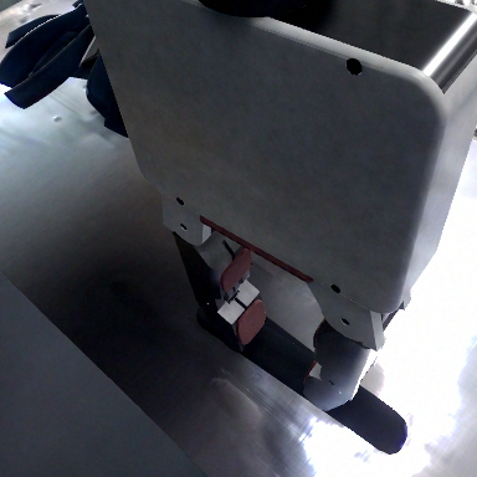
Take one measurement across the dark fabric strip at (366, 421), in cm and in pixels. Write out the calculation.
True size ~ 3.1 cm
Opposite edges: (357, 435), (381, 401)
Size in pixels = sqrt((381 - 357)**2 + (435 - 401)**2) = 42 px
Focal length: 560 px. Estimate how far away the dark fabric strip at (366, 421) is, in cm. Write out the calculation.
Depth = focal length * true size / size in pixels = 560 * 3.1 / 42 = 41.3 cm
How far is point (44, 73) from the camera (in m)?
0.688
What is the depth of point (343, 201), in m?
0.206
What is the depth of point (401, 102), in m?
0.158
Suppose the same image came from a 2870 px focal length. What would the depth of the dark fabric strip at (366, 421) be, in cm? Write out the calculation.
Depth = focal length * true size / size in pixels = 2870 * 3.1 / 42 = 211.8 cm
